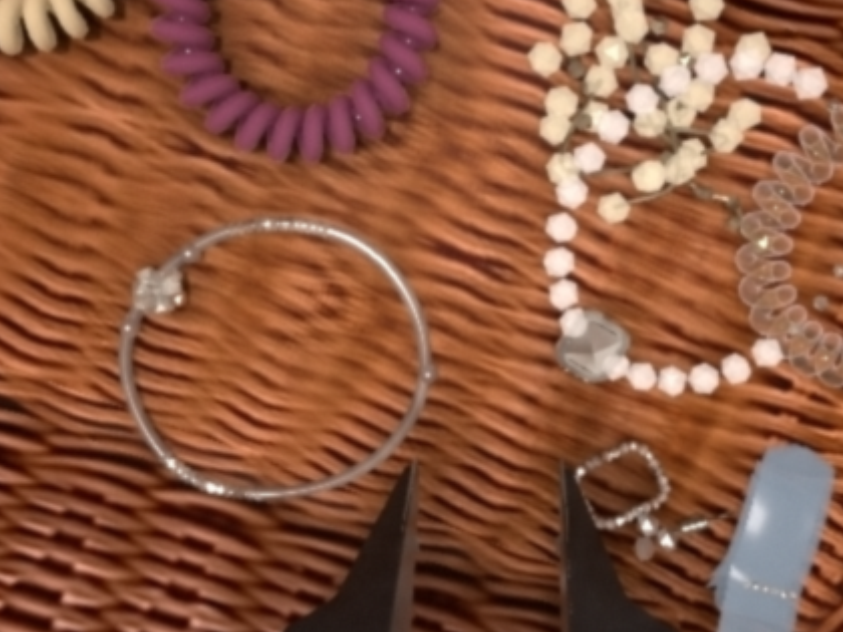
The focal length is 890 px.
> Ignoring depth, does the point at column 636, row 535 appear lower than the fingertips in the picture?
yes
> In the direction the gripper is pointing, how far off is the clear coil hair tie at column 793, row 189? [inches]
1.8
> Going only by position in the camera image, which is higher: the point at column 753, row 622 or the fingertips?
the fingertips
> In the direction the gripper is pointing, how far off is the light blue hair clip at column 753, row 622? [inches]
0.4
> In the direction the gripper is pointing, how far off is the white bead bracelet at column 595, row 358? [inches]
1.2
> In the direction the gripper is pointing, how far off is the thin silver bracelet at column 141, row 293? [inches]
1.7
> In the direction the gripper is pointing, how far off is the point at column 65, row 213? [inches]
2.1
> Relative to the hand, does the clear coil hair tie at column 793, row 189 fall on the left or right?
right
